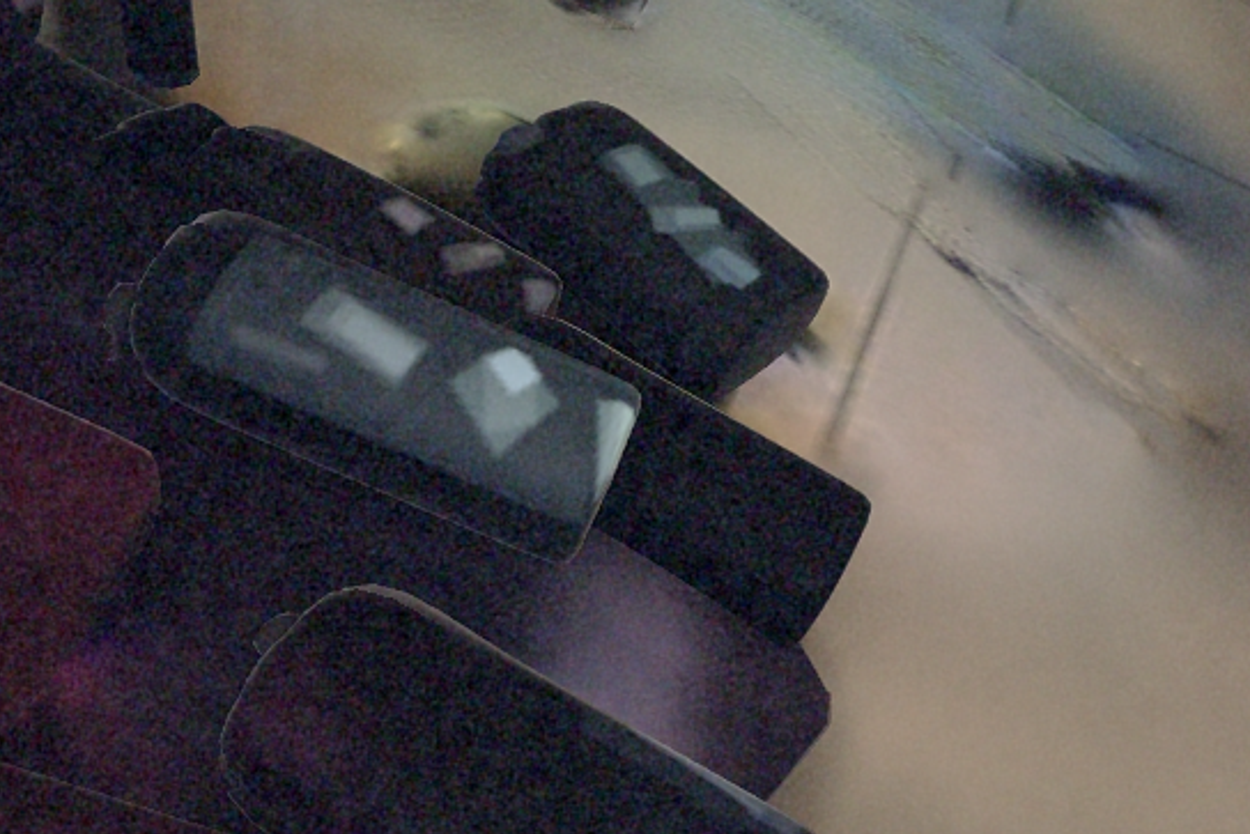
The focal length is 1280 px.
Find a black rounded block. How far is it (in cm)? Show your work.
Position in the image: (745, 311)
Endpoints: (513, 124), (781, 353)
Span in pixels = √((781 - 513)² + (353 - 124)²) = 353 px
Physical span ≈ 15.5 cm
Depth = focal length × physical span / span in pixels = 1280 × 15.5 / 353 = 56.2 cm
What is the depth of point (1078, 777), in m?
0.500
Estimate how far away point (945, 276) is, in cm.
67.2
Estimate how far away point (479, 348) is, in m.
0.390
